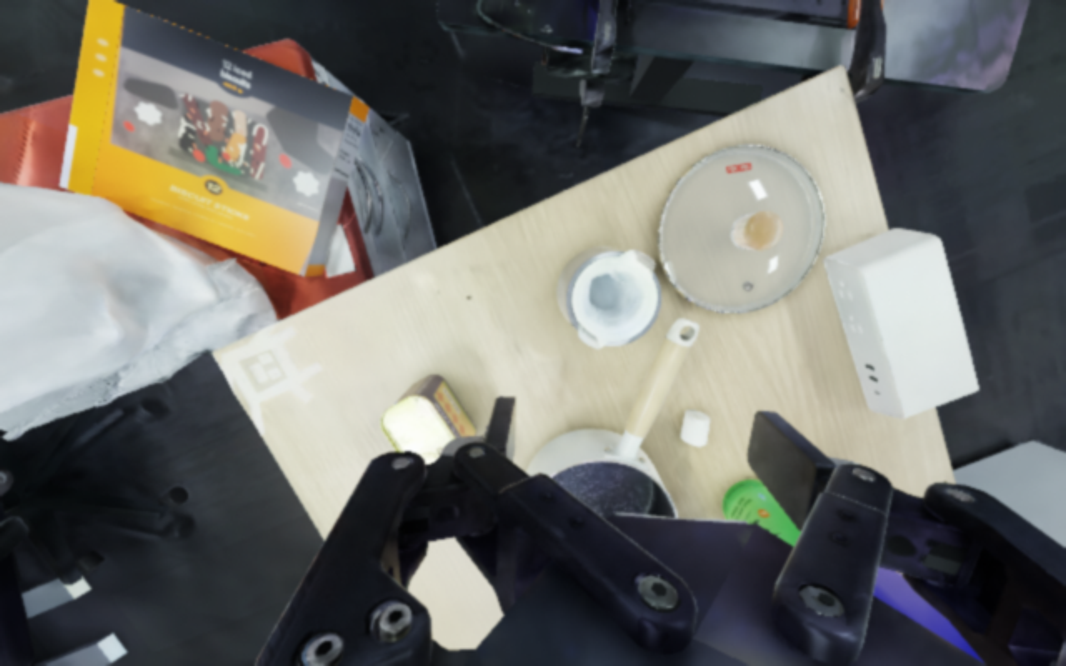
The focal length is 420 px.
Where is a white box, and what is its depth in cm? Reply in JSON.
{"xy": [926, 353], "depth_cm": 40.9}
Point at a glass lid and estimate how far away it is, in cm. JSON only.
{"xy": [755, 202], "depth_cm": 41.1}
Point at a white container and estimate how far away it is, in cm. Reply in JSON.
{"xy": [618, 285], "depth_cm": 42.6}
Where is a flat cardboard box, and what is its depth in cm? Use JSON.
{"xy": [240, 160], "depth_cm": 56.5}
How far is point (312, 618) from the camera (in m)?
0.064
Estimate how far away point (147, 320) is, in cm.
53.5
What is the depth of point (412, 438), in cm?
40.3
